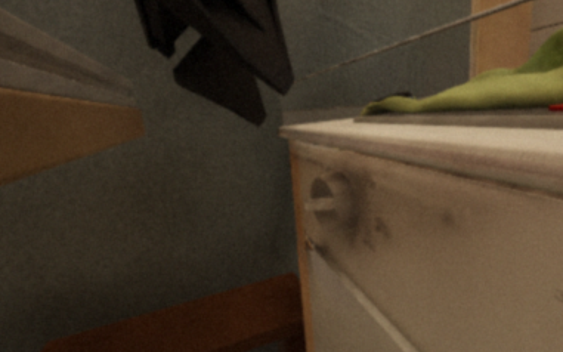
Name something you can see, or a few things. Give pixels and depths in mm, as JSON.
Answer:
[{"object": "oven knob", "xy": [342, 210], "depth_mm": 139}]

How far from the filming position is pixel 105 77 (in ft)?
0.408

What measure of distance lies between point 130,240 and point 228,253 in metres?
0.122

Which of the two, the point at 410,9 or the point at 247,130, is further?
the point at 410,9

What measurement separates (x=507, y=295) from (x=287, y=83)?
0.122 metres

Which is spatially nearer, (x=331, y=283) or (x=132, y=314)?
(x=331, y=283)

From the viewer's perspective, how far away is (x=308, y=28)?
1.047 feet

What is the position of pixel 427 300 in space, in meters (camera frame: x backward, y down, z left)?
(-0.109, 0.049, -0.058)

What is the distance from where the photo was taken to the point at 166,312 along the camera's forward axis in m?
0.321

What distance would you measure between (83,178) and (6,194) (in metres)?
0.071

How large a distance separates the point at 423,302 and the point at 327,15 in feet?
1.120

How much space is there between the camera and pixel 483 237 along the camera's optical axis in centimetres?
8.1

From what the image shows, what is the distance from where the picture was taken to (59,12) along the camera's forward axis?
0.236 meters

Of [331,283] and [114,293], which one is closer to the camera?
[331,283]

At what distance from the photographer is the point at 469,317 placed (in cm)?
9.2

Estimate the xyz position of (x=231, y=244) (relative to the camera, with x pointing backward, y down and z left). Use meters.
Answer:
(-0.352, 0.091, 0.071)

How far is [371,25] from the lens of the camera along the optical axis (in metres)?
0.347

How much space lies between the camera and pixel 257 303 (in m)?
0.323
